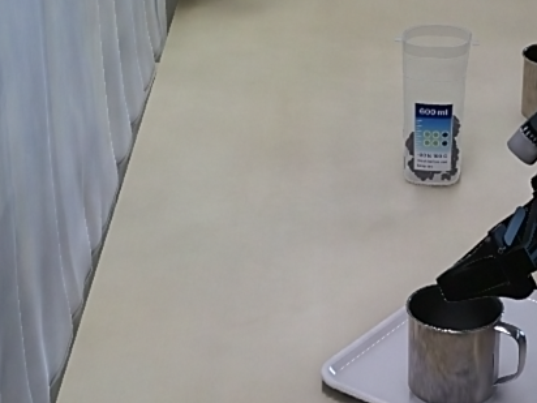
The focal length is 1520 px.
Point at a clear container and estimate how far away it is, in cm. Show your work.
Position in the image: (443, 118)
Opposite edges: (437, 24), (437, 185)
Span in pixels = 185 - 24 = 161 px
Real span ≈ 17.8 cm
Distance from the camera = focal length · real span / span in pixels = 1520 · 17.8 / 161 = 168.0 cm
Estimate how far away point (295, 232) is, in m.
1.602
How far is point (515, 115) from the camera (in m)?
1.885
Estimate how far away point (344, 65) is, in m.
2.041
